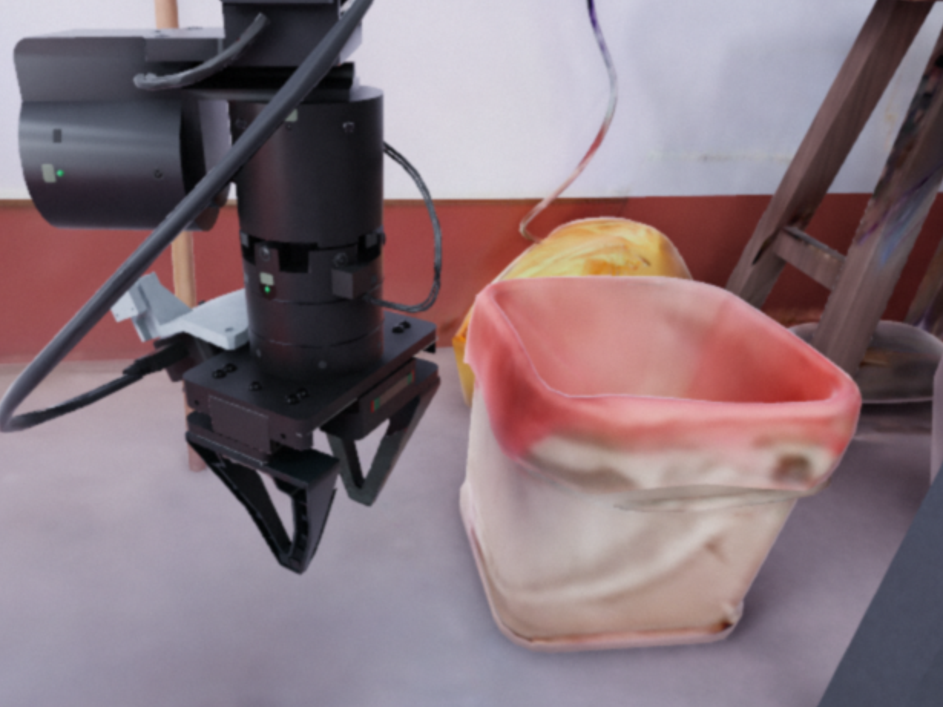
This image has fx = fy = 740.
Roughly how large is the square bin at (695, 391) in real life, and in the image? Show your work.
Physical size ≈ 23.6 cm
Edge pixels: (468, 464), (838, 464)
Size in pixels = 838 − 468 = 370 px
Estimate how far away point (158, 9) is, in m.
0.58
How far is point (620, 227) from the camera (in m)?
0.76
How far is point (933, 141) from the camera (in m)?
0.59
